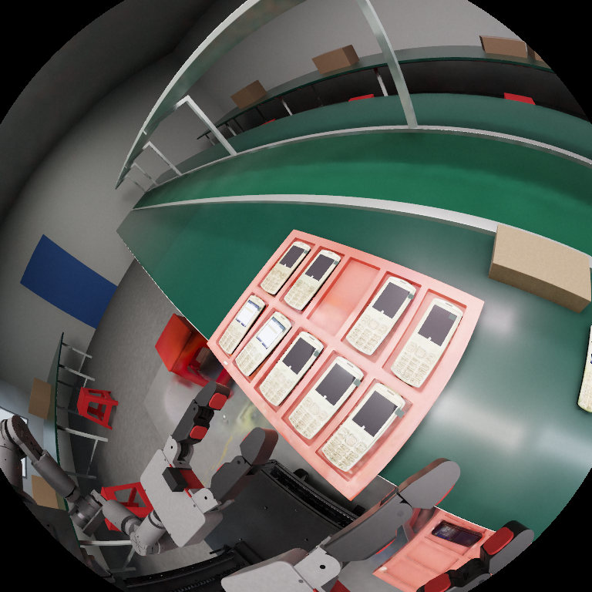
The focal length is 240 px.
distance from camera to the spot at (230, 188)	1001 millimetres
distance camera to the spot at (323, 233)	536 millimetres
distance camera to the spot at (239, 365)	436 millimetres
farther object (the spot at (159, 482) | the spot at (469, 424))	the spot at (159, 482)
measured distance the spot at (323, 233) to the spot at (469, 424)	477 millimetres
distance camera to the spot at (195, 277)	737 millimetres
